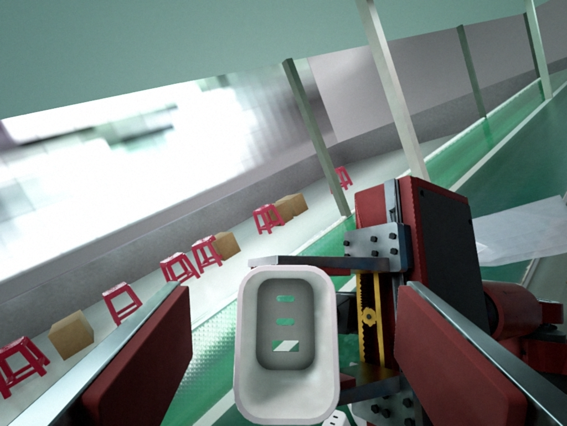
<question>Depth estimate for point [441, 342], please.
1) 12.5 cm
2) 6.1 cm</question>
<answer>2</answer>
<question>Estimate the camera's range to point [326, 402].
1) 8.2 cm
2) 14.5 cm</question>
<answer>1</answer>
<question>Checking: how far is point [441, 342] from point [163, 333]?
1) 10.1 cm
2) 6.2 cm</question>
<answer>2</answer>
<question>Point [412, 285] — depth?
1) 5.3 cm
2) 8.1 cm
3) 18.9 cm
4) 12.4 cm</question>
<answer>2</answer>
<question>how much further is point [196, 334] than point [294, 389] from the cam
1) 222.0 cm
2) 135.4 cm
3) 364.0 cm
4) 82.6 cm</question>
<answer>4</answer>
<question>How much distance separates the camera from point [184, 342]?
1) 16.8 cm
2) 7.9 cm</question>
<answer>2</answer>
